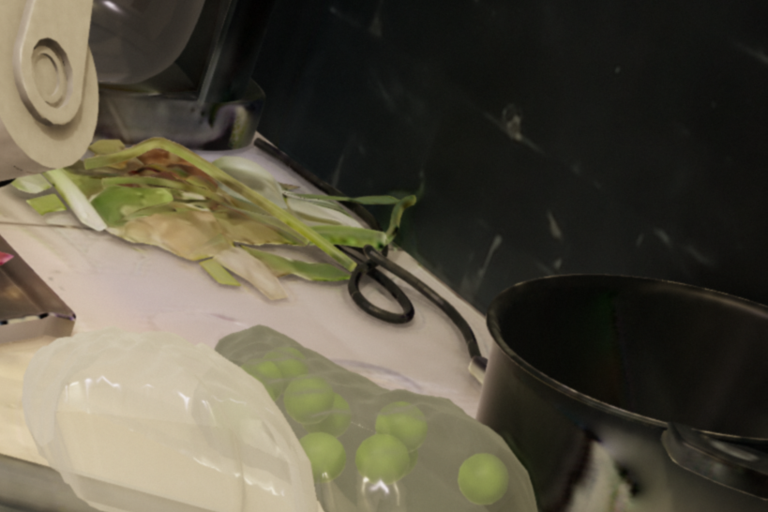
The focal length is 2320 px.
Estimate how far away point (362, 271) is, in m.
1.392
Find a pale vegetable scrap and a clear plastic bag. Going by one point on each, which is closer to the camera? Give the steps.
Pale vegetable scrap: at (248, 265), depth ≈ 135.9 cm
Clear plastic bag: at (221, 451), depth ≈ 99.1 cm
Compare the depths: 99.1 < 135.9
Closer to the camera: clear plastic bag
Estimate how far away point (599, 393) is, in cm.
125.5
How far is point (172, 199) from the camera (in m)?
1.371
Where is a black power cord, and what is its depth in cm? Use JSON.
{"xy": [363, 269], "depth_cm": 139.4}
